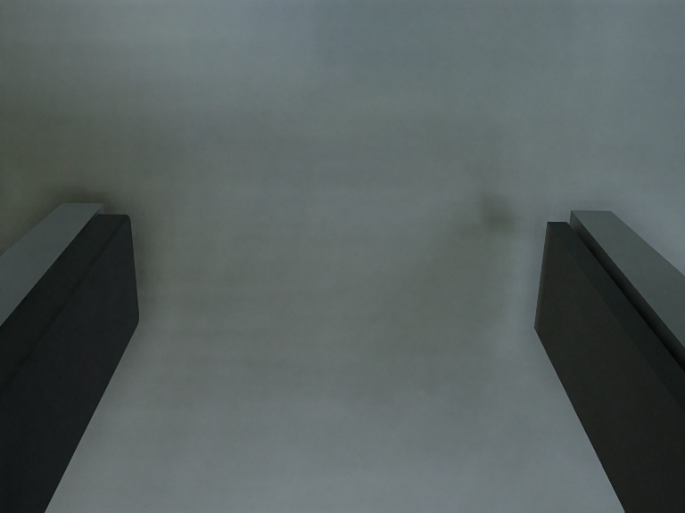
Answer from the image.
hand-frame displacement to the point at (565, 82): Right: 3 centimeters; up: 2 centimeters; forward: 2 centimeters.
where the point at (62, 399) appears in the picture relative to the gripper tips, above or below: Below.
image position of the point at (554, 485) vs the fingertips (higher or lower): Lower.
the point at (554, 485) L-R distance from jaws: Right: 3 centimeters.
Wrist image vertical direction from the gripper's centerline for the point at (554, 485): Down.
